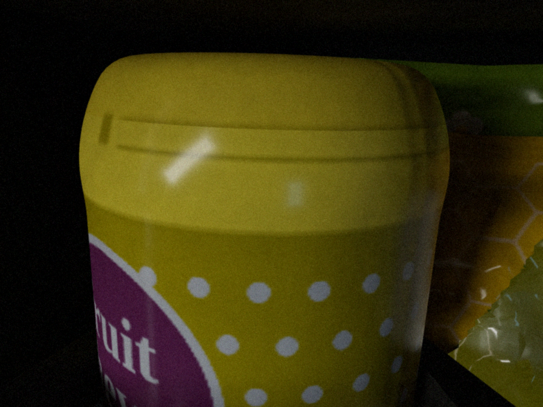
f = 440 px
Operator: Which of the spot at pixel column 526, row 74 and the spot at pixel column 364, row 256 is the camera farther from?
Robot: The spot at pixel column 526, row 74
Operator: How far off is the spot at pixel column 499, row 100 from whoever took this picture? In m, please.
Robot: 0.094 m
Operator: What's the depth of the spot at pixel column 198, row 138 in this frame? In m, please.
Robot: 0.046 m
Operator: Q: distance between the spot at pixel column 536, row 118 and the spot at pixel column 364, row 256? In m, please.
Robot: 0.065 m
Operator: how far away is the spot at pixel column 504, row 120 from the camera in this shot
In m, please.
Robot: 0.093 m
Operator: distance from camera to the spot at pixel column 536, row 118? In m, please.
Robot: 0.091 m
